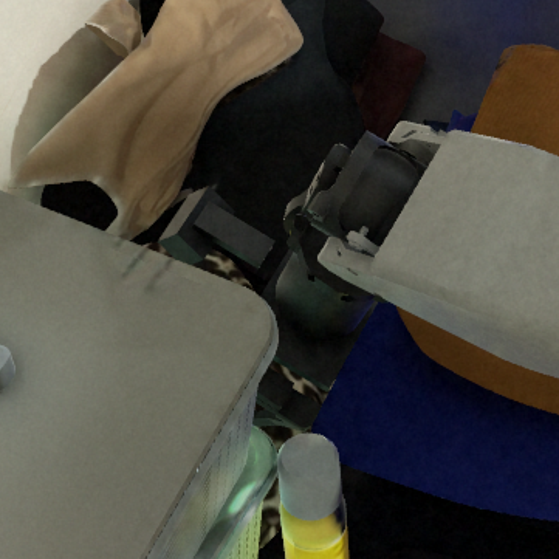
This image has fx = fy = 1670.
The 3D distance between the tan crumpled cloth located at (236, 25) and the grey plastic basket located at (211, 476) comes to forty-two centimetres.
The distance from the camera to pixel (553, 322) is eighty centimetres.
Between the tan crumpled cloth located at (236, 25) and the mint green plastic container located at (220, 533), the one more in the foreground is the mint green plastic container.
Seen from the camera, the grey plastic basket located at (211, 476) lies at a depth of eighty-eight centimetres.
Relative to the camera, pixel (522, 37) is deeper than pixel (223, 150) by nineteen centimetres.
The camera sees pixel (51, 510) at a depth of eighty centimetres.
